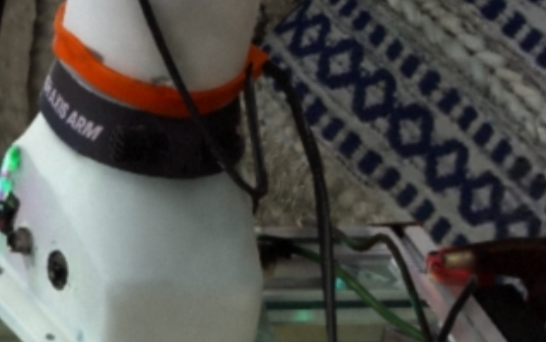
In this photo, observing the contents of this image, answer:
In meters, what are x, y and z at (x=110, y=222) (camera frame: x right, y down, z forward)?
(-0.094, 0.030, 3.047)

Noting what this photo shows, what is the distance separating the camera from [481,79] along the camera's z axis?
376.0 cm

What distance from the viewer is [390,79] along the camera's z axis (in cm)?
380.8

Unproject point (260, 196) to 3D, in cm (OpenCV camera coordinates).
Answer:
(-0.7, 1.5, 303.0)

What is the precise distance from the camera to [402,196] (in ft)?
12.40

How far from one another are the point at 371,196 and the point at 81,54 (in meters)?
0.76

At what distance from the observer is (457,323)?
3241mm

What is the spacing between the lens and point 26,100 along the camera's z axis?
3782 millimetres

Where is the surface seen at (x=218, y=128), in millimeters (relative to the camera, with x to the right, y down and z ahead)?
(-32, -25, 3076)

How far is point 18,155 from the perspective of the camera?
3.10 metres

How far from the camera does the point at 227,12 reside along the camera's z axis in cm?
303.9

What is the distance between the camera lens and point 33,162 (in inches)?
121.69

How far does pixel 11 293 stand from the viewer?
3.10m
